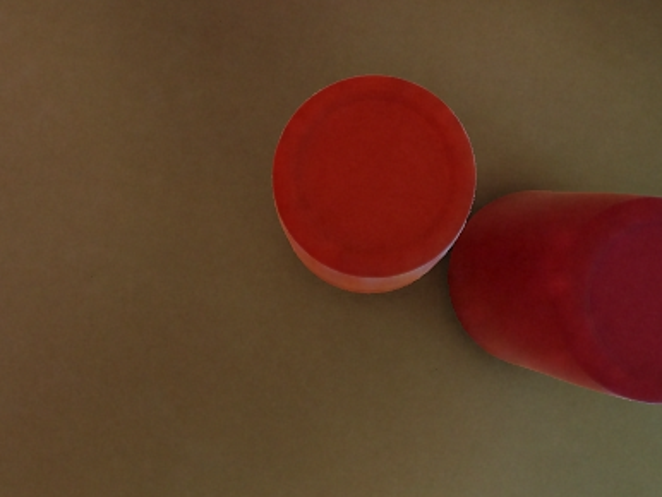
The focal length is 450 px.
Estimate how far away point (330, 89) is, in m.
0.11
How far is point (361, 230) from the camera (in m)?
0.11
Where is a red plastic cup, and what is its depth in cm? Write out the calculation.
Position in the image: (385, 215)
Edges: (297, 255), (447, 105)
Apparent size = √((447 − 297)² + (255 − 105)²) = 212 px
True size ≈ 5.5 cm
Depth = focal length × true size ÷ apparent size = 450 × 5.5 ÷ 212 = 11.7 cm
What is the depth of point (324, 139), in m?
0.11
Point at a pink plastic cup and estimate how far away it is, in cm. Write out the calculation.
Position in the image: (626, 324)
Edges: (587, 388), (626, 193)
Apparent size = √((626 − 587)² + (388 − 193)²) = 199 px
True size ≈ 5.3 cm
Depth = focal length × true size ÷ apparent size = 450 × 5.3 ÷ 199 = 12.0 cm
